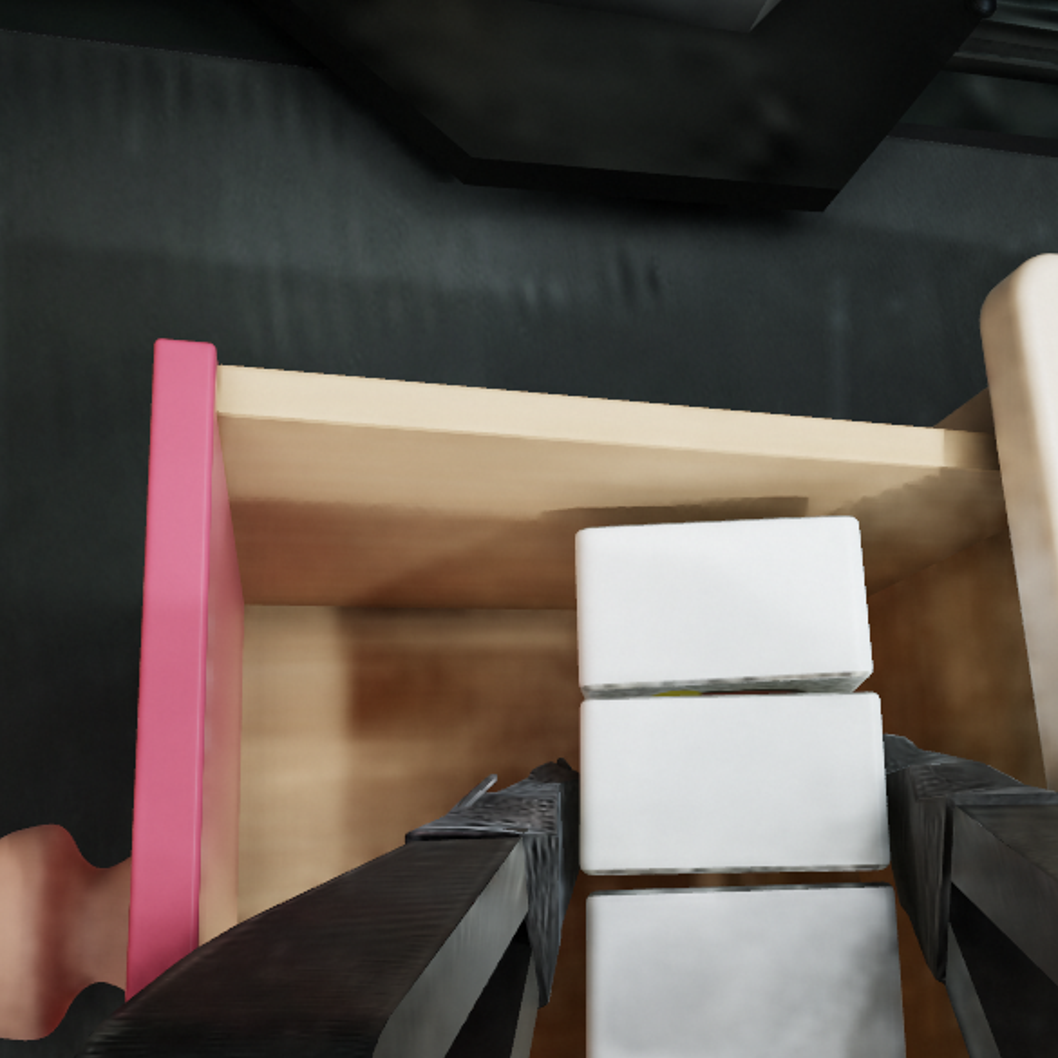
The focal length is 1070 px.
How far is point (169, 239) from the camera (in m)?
0.207
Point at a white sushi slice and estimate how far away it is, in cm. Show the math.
Location: (673, 773)
Edge pixels: (580, 786), (886, 781)
Apparent size = √((886 - 580)² + (786 - 781)²) = 306 px
True size ≈ 3.7 cm
Depth = focal length · true size / apparent size = 1070 · 3.7 / 306 = 12.9 cm
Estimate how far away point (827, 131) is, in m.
0.246
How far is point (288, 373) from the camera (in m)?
0.112
